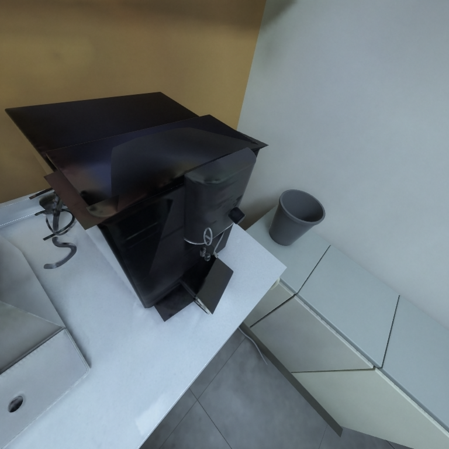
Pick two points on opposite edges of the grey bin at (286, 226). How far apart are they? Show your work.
Real size: about 17.9 cm
Edges: (279, 198), (305, 233)
Apparent size = sqrt((305 - 279)^2 + (233 - 198)^2) = 44 px
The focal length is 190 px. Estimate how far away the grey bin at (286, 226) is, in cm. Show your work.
Depth = focal length * real size / apparent size = 190 * 17.9 / 44 = 77.3 cm
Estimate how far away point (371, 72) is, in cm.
56.2
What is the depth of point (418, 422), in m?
0.615
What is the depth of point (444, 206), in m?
0.595
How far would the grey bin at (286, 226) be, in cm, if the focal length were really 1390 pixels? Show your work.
Depth = focal length * real size / apparent size = 1390 * 17.9 / 44 = 565.5 cm
